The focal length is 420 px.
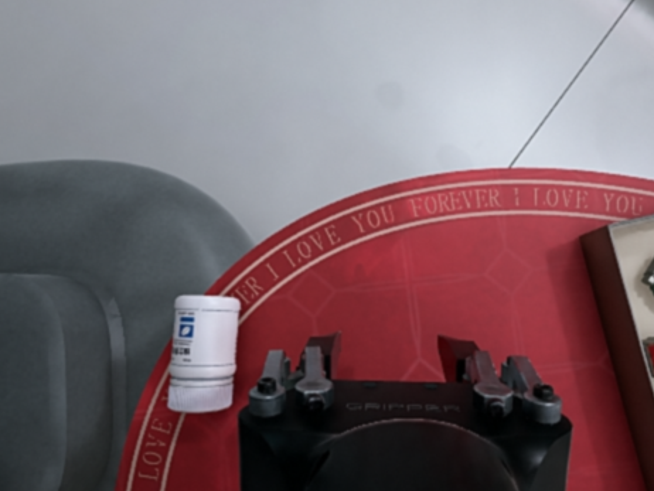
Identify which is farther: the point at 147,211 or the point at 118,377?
the point at 147,211

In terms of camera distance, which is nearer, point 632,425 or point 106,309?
point 632,425

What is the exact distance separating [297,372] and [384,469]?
0.322 ft

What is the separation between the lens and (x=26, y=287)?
0.415 metres

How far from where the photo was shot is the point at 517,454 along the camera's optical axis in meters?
0.093

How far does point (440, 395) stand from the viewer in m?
0.124

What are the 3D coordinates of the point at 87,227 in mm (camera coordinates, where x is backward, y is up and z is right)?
(-502, 17, -265)

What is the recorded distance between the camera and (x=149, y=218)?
50.1 cm

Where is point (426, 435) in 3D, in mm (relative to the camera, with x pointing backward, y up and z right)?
(-79, -38, 20)

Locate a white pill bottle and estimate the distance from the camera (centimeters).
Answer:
(196, 362), 25.9 centimeters

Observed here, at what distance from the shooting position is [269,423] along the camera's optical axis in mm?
109

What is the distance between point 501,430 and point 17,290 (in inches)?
17.78

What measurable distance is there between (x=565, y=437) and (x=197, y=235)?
45.3 centimetres

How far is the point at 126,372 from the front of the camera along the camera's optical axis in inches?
18.21

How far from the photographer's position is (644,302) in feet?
0.883

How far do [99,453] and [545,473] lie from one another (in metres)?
0.458

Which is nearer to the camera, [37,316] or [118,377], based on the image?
[37,316]

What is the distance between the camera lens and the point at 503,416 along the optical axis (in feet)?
0.359
